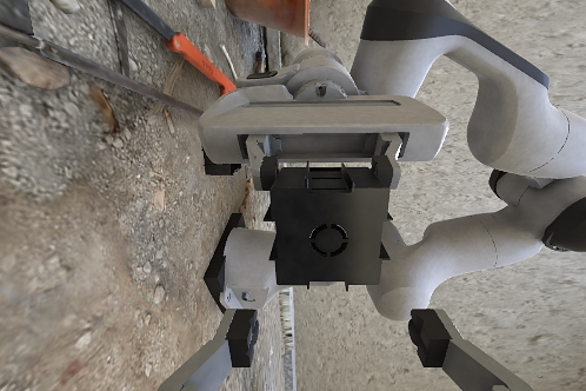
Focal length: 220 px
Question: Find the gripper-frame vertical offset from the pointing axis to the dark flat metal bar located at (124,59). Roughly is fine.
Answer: Up: 0.15 m.

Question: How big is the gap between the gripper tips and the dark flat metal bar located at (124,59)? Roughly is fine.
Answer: 0.30 m.

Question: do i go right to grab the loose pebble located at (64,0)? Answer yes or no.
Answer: No.

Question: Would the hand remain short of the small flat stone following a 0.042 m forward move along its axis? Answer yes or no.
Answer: Yes.

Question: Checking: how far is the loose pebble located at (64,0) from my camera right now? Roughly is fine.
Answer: 0.16 m.

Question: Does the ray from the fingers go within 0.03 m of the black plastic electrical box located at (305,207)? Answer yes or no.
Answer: No.

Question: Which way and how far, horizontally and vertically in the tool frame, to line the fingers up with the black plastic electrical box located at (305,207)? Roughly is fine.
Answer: Left: 0.01 m / up: 0.05 m.

